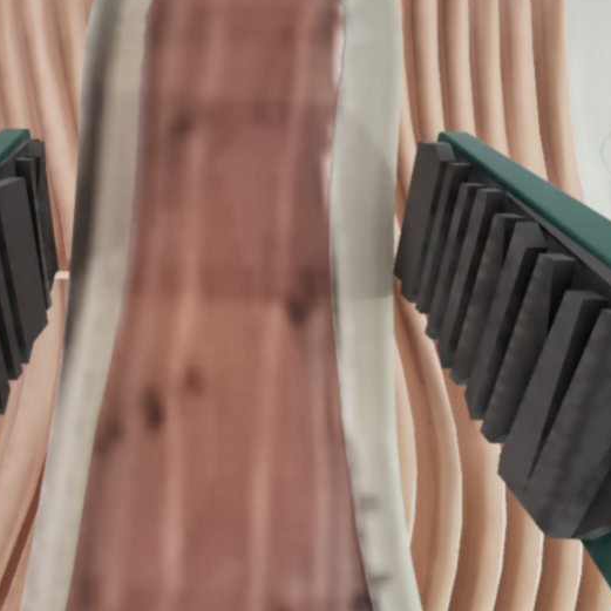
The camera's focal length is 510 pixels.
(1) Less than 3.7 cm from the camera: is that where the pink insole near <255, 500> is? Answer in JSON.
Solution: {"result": false}
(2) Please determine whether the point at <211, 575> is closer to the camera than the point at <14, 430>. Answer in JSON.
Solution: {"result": true}
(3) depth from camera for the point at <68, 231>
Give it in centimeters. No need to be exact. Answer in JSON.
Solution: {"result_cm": 12}
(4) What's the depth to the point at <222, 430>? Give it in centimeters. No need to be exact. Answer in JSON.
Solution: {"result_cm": 8}
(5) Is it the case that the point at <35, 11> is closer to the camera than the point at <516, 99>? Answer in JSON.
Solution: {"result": true}
